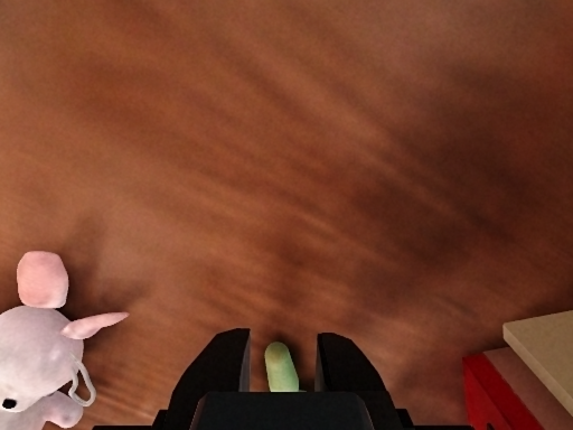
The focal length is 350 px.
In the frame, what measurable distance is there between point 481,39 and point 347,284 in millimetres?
99

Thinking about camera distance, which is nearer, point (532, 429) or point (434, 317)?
point (532, 429)

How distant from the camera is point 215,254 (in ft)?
0.455

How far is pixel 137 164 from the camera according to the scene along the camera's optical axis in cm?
12.7

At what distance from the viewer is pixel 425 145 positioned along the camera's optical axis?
12.6 cm

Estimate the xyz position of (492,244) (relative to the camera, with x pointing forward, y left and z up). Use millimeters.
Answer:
(139, -82, -12)

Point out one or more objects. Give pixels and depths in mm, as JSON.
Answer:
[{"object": "green stuffed toy", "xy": [278, 372], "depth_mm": 143}, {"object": "pink stuffed toy", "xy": [33, 339], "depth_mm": 124}]

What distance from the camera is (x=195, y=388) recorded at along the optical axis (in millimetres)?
93

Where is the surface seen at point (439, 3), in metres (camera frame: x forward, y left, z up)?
(0.112, -0.049, 0.068)

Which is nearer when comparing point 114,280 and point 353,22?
point 353,22

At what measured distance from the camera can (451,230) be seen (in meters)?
0.137

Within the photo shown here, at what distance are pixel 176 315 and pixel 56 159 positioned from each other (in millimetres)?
75

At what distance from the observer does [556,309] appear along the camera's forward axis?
14.8cm

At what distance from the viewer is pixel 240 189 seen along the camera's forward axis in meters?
0.131

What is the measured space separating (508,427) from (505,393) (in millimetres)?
13

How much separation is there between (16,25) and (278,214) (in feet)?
0.348

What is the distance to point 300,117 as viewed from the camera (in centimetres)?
12.3
